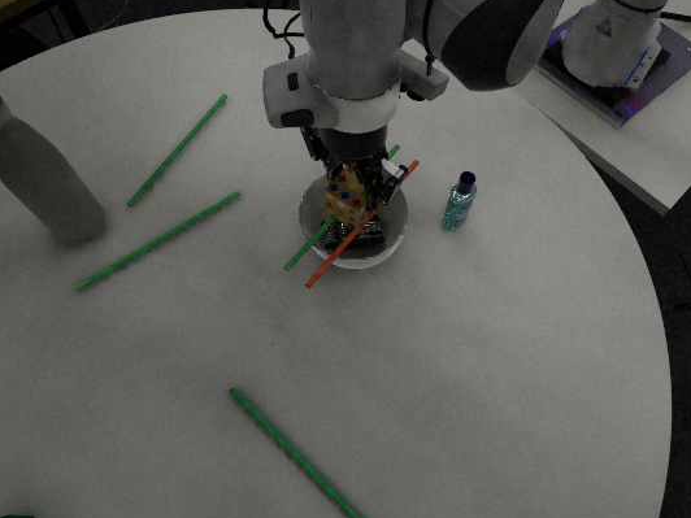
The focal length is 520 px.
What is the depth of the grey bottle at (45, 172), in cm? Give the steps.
Real size ~ 7.3 cm
Opposite edges: (19, 199), (63, 155)
Size in the image = sqrt((63 - 19)**2 + (199 - 155)**2) = 62 px
Distance = focal length * real size / size in the image = 520 * 7.3 / 62 = 61.2 cm
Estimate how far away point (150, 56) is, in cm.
92.2
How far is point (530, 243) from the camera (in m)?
0.83
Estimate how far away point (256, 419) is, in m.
0.65
